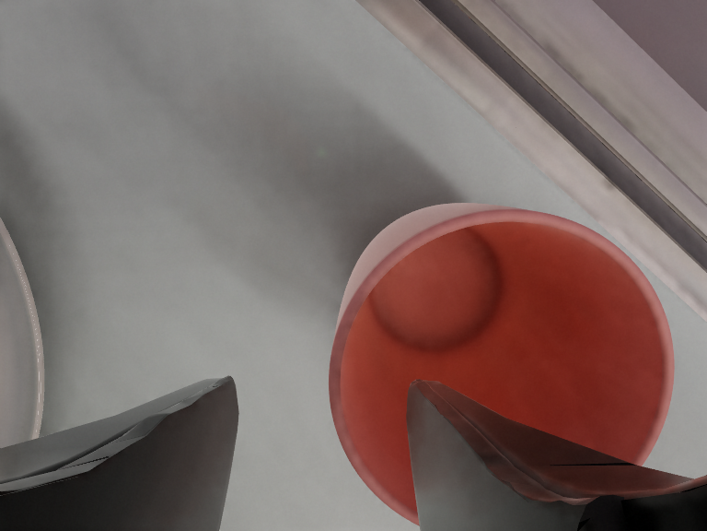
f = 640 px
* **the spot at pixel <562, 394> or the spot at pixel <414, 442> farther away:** spot at pixel <562, 394>
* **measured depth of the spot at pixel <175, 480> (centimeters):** 8
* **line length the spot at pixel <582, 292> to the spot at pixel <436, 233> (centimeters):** 7
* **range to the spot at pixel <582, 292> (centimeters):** 18
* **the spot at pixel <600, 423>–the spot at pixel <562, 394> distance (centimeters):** 2
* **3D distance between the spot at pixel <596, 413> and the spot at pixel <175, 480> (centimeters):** 12
